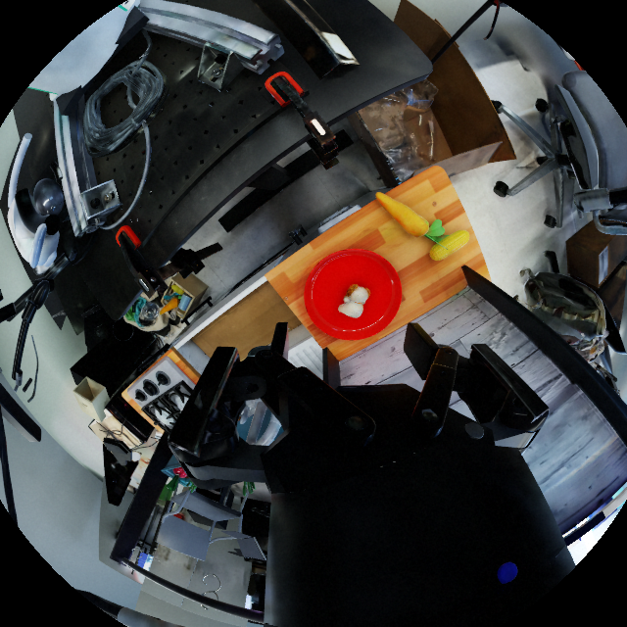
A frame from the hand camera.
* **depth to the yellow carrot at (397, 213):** 37.8 cm
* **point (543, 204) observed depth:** 81.6 cm
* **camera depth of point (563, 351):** 18.6 cm
